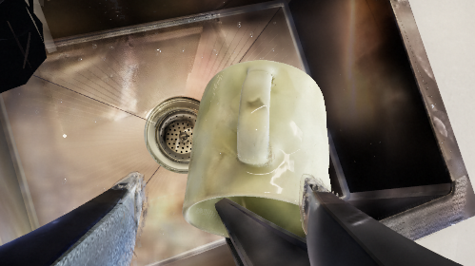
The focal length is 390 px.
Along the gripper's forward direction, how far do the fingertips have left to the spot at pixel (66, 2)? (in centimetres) approx. 38.9 centimeters
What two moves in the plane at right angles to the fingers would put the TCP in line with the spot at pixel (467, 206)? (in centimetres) 25.9 centimeters to the right / 17.5 centimeters down
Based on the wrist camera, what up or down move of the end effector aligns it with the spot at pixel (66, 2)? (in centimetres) 1.7 centimeters up
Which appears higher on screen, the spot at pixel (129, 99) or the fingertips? the spot at pixel (129, 99)
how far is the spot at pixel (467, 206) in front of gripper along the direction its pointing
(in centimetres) approx. 24.7 centimeters
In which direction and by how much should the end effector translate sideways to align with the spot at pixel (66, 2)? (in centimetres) 19.2 centimeters to the left
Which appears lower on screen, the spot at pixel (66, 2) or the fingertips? the fingertips
